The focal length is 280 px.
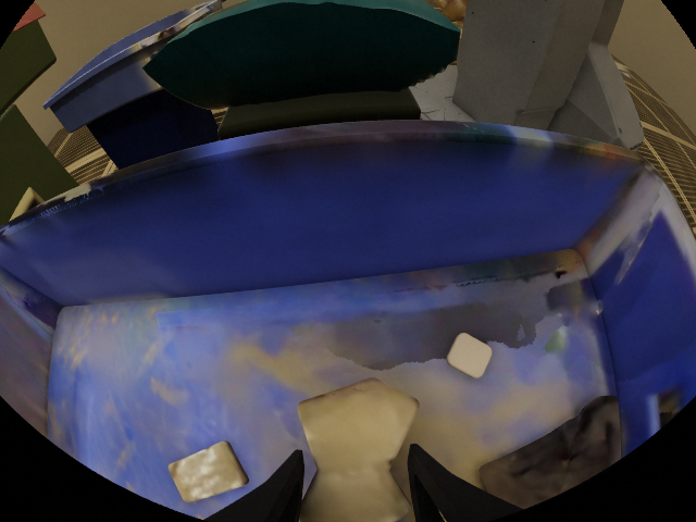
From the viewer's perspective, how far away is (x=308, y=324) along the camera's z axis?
0.196 metres

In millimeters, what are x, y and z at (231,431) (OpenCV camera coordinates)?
(-82, 119, 160)

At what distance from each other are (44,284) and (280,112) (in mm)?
333

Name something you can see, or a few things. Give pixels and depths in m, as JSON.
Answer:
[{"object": "teal cushion", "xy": [381, 30], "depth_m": 0.204}]

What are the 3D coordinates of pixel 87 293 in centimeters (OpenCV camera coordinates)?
(-24.9, 3.1, 18.5)

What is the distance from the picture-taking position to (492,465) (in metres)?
0.135

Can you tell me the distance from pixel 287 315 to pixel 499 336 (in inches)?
6.25

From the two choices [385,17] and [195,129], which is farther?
[195,129]

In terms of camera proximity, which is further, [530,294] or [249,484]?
[530,294]

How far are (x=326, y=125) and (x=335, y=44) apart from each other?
0.196 m

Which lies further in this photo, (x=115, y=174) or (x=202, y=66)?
(x=202, y=66)

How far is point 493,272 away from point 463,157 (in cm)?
12.7

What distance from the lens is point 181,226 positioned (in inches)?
5.22

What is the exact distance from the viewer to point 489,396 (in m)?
0.163

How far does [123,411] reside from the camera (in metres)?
0.160

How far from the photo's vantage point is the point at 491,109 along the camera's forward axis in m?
0.421

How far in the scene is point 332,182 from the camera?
12.2 centimetres

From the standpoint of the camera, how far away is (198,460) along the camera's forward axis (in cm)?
14.3
